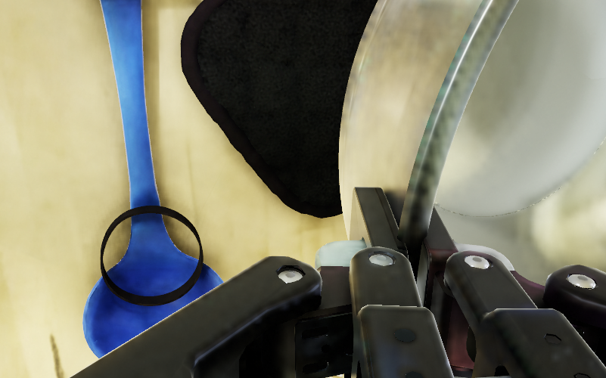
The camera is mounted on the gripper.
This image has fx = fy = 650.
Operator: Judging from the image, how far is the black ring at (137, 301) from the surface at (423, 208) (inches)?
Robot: 11.2 in
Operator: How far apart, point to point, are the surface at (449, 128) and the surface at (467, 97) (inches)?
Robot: 0.3 in
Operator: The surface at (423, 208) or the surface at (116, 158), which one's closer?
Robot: the surface at (423, 208)
